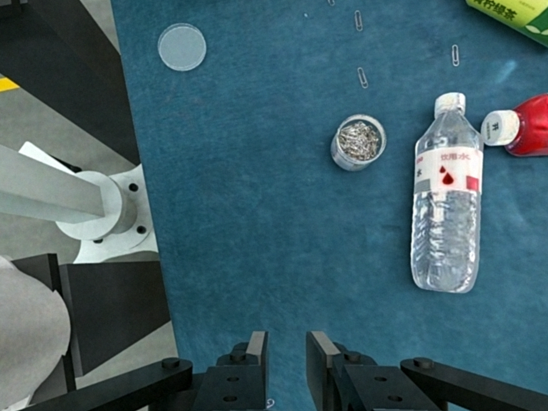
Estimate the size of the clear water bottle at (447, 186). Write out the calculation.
Real size ~ 20.6 cm
Endpoints: (443, 291), (451, 110)
Apparent size = sqrt((451 - 443)**2 + (291 - 110)**2) = 181 px
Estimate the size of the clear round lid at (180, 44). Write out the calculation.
Real size ~ 6.5 cm
Endpoints: (173, 24), (190, 69)
Apparent size = sqrt((190 - 173)**2 + (69 - 24)**2) = 48 px
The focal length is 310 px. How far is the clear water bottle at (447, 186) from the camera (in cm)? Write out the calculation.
Distance = focal length * real size / apparent size = 310 * 20.6 / 181 = 35.3 cm
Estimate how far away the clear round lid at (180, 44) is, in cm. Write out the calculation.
Distance = focal length * real size / apparent size = 310 * 6.5 / 48 = 42.0 cm
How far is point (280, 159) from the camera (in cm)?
40.5
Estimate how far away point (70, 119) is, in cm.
72.5
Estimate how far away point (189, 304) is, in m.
0.39
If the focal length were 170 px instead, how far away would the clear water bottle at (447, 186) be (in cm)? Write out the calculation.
Distance = focal length * real size / apparent size = 170 * 20.6 / 181 = 19.3 cm
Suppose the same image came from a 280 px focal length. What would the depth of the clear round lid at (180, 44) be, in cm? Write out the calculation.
Distance = focal length * real size / apparent size = 280 * 6.5 / 48 = 37.9 cm
